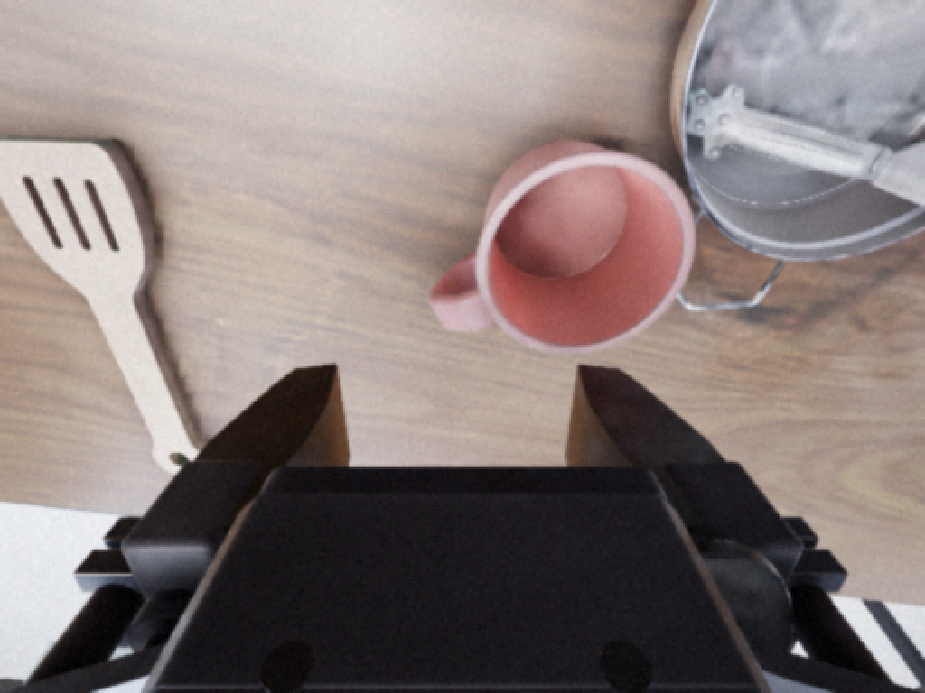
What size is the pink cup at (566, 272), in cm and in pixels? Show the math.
True size ≈ 5.8 cm
Endpoints: (523, 342), (638, 157)
Size in the image = √((638 - 523)² + (342 - 157)²) = 218 px
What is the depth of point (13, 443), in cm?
22.6
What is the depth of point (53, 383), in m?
0.21
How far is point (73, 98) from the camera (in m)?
0.14
